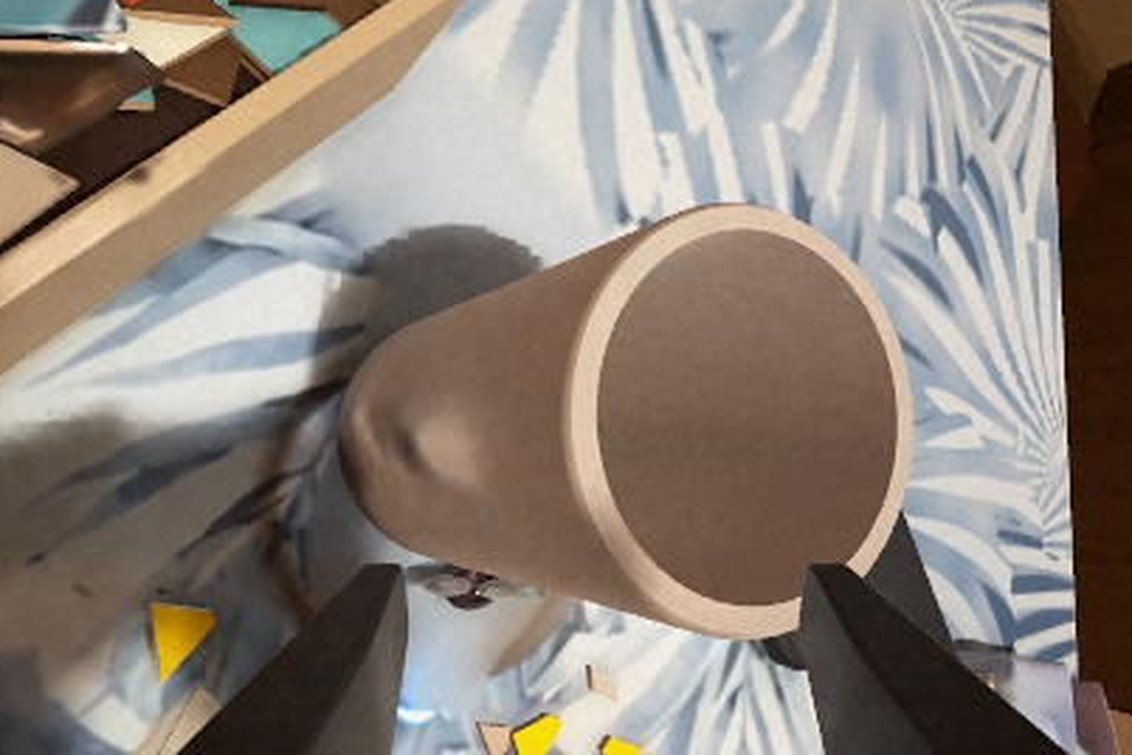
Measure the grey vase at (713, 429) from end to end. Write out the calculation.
True size: about 14.0 cm
Edges: (416, 554), (900, 351)
Size in the image = sqrt((900 - 416)^2 + (554 - 351)^2) = 525 px
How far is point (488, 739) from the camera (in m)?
0.269
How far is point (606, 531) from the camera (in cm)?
14.0
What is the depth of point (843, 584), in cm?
8.3
